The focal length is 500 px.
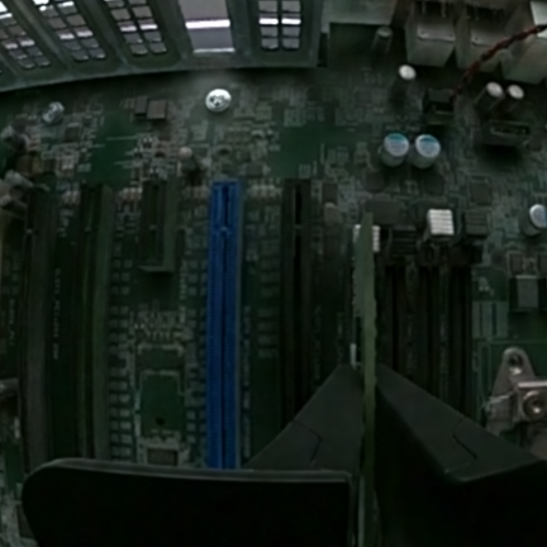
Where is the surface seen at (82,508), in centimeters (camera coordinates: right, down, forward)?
(-1.6, 1.9, 3.7)

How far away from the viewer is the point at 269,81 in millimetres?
152

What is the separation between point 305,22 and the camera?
130 mm

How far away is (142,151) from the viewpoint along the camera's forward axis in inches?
5.95

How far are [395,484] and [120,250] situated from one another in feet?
0.35

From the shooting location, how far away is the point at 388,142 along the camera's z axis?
140mm

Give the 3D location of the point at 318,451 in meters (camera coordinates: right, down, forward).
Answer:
(0.006, 0.024, 0.064)

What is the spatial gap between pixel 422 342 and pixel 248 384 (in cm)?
5.1

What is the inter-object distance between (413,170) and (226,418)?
92 millimetres

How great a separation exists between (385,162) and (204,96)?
6.1 centimetres

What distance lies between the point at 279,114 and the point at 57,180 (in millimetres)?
75

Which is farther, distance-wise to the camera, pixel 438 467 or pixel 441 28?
pixel 441 28

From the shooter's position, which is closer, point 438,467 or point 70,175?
point 438,467

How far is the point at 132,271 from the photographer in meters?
0.15

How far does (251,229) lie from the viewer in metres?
0.15

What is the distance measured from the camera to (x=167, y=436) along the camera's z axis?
0.14 m

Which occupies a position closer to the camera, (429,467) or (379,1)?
(429,467)

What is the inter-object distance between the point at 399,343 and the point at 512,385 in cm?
3.9

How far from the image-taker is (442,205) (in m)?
0.14

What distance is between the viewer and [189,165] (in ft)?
0.46

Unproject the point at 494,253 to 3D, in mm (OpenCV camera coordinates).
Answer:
(68, -6, 142)
